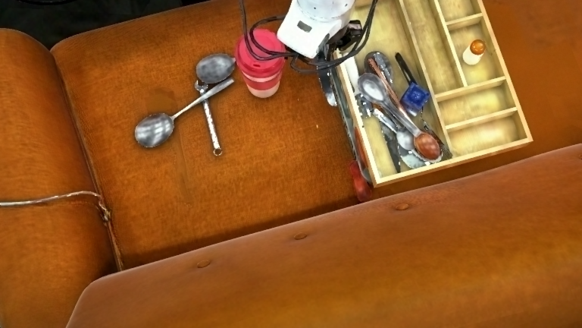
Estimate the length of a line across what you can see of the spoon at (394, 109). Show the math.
True span: about 15.7 cm
Endpoints: (360, 75), (419, 135)
Span in the image = sqrt((419 - 360)^2 + (135 - 75)^2) = 84 px
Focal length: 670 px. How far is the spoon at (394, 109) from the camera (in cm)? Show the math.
Distance = focal length * true span / span in the image = 670 * 15.7 / 84 = 125.2 cm
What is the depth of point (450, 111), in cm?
128.8
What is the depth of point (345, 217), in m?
1.165
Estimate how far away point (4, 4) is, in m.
1.967
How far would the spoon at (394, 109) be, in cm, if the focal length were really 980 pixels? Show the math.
Distance = focal length * true span / span in the image = 980 * 15.7 / 84 = 183.2 cm
